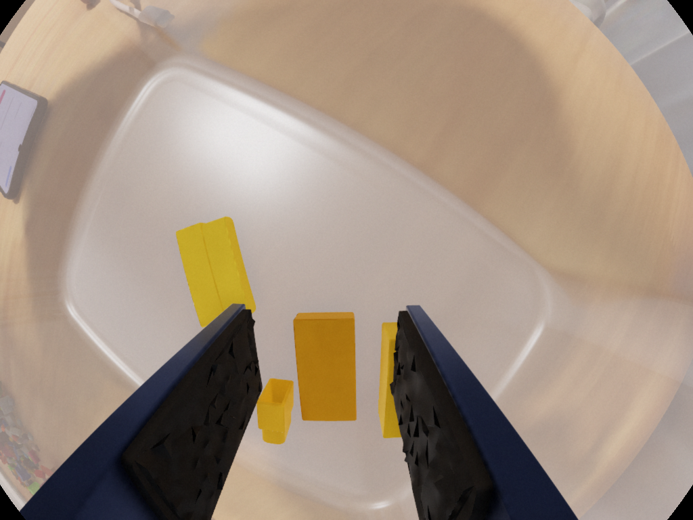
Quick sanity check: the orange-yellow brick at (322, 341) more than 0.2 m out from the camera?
Nope.

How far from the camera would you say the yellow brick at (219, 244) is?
0.093 m.

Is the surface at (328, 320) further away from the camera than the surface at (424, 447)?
Yep.

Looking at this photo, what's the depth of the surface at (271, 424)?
0.086 m.

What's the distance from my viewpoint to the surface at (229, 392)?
0.050 m.

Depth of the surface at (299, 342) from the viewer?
0.091 m.

